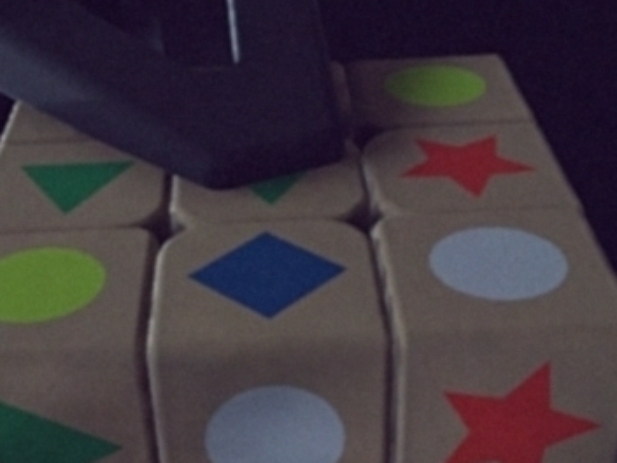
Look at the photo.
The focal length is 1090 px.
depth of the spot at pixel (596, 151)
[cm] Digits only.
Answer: 152.2
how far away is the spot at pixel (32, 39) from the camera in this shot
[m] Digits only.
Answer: 0.116
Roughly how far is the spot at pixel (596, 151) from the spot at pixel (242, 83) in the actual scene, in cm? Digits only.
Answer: 147.0
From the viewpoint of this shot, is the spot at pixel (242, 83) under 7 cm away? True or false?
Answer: false
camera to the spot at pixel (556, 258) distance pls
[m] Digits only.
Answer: 0.090
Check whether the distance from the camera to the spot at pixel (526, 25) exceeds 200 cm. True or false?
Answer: false
